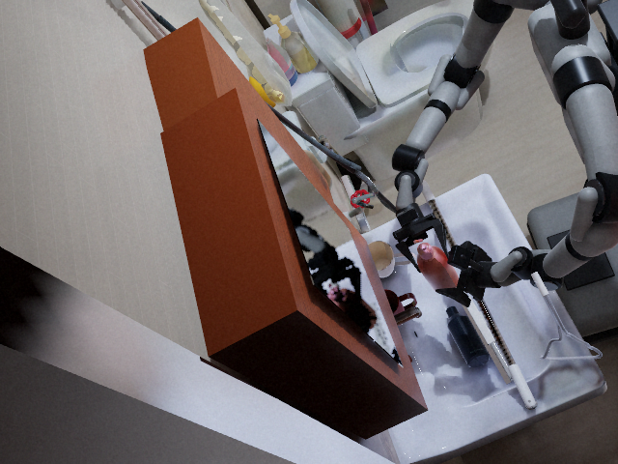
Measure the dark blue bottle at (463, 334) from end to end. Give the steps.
Actual span ≈ 14.3 cm
Endpoints: (453, 315), (481, 365)
Span in pixels = sqrt((481 - 453)^2 + (365 - 315)^2) = 57 px
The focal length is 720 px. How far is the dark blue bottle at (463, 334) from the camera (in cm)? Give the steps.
Distance from the camera = focal length * actual span / span in pixels = 720 * 14.3 / 57 = 180.6 cm
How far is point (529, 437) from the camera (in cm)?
231.7
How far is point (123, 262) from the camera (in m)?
0.83
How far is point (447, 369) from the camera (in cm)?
177.4
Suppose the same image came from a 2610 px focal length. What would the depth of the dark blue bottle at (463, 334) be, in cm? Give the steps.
Distance from the camera = focal length * actual span / span in pixels = 2610 * 14.3 / 57 = 654.8 cm
